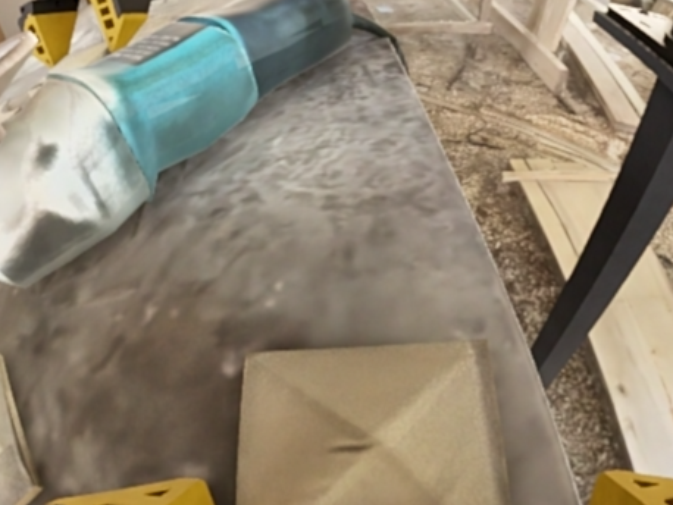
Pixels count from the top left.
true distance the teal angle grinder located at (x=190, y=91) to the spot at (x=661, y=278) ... 48.6 inches
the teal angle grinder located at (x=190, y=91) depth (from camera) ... 6.6 inches
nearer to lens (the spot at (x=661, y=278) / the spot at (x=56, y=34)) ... The spot at (x=56, y=34)
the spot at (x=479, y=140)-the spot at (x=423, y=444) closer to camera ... The spot at (x=423, y=444)
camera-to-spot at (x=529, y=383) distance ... 4.3 inches
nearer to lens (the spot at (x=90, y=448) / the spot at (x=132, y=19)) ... The spot at (x=90, y=448)
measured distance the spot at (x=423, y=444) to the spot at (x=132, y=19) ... 14.3 inches
